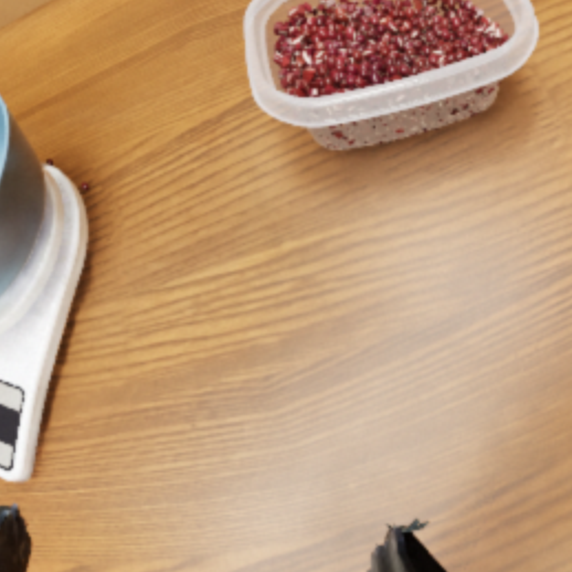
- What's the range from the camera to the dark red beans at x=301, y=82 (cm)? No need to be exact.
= 27
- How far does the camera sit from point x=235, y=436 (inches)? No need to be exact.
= 11
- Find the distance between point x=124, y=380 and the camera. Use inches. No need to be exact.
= 12
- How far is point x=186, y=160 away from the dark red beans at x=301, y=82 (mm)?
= 114
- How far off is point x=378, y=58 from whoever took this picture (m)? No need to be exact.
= 0.29
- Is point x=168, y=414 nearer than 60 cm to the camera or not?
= Yes
